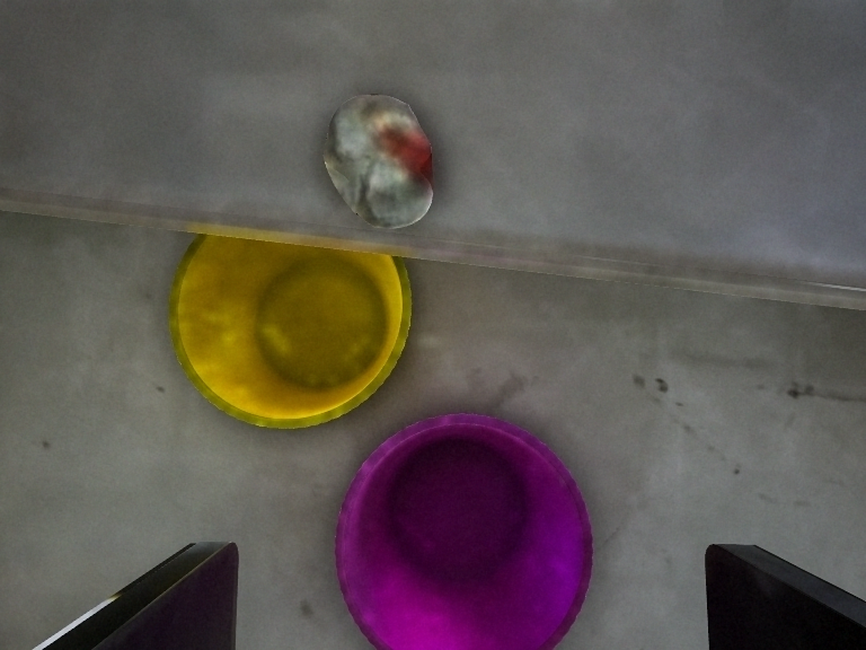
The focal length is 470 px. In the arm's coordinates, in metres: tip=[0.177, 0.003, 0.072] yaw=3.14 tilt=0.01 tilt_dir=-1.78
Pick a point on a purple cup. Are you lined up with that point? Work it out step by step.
Purple cup: pixel (473, 508)
Where the gripper would land: (455, 505)
Offset right in the image ≈ 0.005 m
Offset up in the image ≈ 0.000 m
Image right, in the arm's axes = (cos(yaw), sin(yaw)) = (cos(3.14), sin(3.14)) = (-1.000, 0.002)
Image up, in the arm's axes = (-sin(yaw), cos(yaw)) = (-0.002, -1.000)
Move = offset right × image right + offset up × image up = 0.005 × (-1.000, 0.002) + 0.000 × (-0.002, -1.000) = (-0.005, 0.000) m
Target = tip + move = (0.177, 0.003) + (-0.005, 0.000) = (0.172, 0.003) m
Length of the move = √((-0.005)² + 0.000²) = 0.005 m
Lined up (within 0.02 m)? 0.005 < 0.02, so yes
